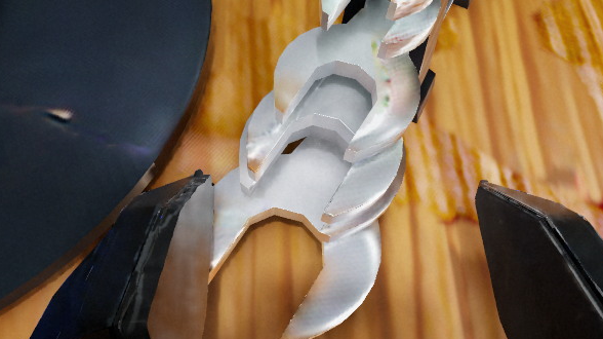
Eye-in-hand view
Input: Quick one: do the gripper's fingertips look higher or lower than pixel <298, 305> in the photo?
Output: The gripper's fingertips are higher in the photo.
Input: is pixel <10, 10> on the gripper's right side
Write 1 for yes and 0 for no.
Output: 0
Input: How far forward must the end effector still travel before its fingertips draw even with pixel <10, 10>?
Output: 1.6 inches ahead.
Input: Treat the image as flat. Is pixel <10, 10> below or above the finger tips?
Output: Pixel <10, 10> appears above the finger tips in the image.
